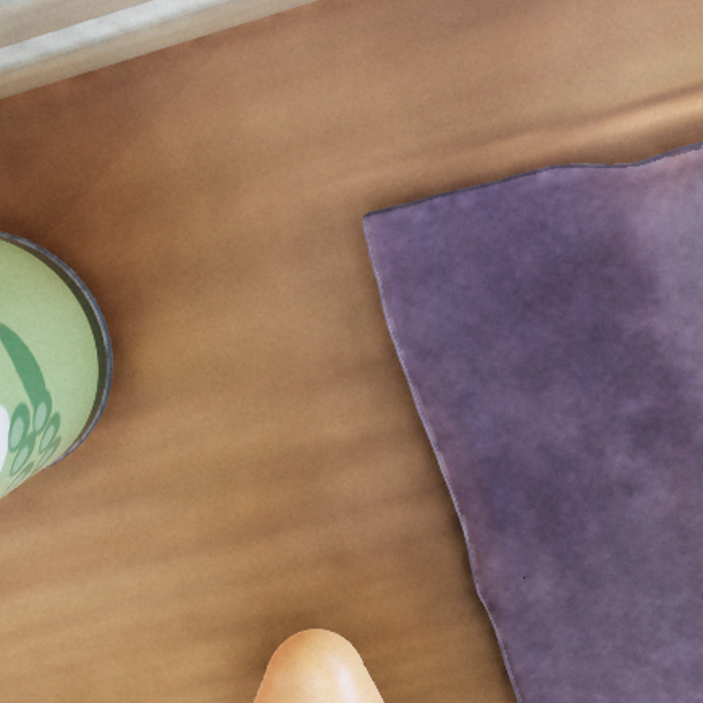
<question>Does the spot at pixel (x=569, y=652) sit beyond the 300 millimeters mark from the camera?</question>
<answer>no</answer>
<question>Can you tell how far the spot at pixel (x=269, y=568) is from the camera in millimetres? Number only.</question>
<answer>147</answer>
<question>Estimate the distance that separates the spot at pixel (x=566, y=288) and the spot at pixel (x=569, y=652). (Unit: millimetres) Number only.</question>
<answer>65</answer>
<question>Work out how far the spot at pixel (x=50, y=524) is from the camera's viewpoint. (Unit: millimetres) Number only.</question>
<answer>147</answer>
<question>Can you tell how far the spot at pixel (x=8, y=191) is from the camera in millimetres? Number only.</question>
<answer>139</answer>
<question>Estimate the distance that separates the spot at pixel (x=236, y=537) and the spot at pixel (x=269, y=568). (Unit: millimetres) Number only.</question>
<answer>8</answer>
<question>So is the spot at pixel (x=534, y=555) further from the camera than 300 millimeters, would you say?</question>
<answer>no</answer>
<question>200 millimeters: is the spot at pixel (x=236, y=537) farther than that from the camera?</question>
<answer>no</answer>
